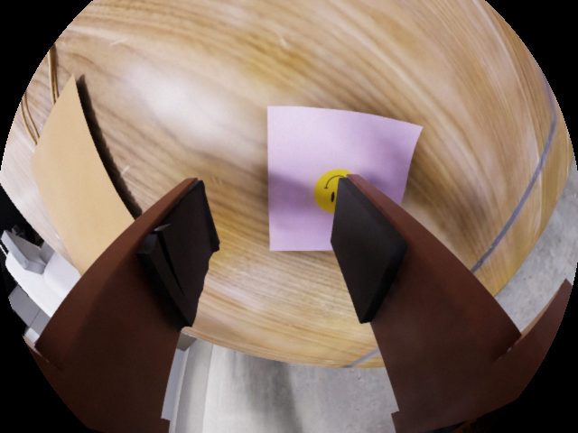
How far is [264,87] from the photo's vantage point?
7.5cm

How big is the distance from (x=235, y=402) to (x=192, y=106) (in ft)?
3.82

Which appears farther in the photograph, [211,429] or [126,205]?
[211,429]

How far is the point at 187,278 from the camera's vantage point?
43mm

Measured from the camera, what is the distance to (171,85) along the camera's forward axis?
0.07 m

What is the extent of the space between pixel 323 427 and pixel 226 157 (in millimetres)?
670

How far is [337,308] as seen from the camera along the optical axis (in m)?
0.15

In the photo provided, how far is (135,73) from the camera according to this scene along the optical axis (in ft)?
0.20

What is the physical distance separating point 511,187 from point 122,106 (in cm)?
30.8

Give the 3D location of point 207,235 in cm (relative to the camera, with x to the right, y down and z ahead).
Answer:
(-2.7, 0.6, 6.2)

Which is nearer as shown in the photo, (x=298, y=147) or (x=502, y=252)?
(x=298, y=147)

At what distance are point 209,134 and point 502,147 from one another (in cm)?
21.1

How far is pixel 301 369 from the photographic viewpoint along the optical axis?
54.8 centimetres

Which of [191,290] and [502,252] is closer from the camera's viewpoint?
[191,290]

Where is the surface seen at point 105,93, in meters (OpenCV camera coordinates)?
(-0.102, -0.068, 0.063)

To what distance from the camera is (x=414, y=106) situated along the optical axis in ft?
0.26

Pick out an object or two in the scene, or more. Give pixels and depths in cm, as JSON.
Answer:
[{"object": "brown paper bag", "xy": [74, 207], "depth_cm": 8.6}]

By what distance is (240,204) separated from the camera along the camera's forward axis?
0.10 m
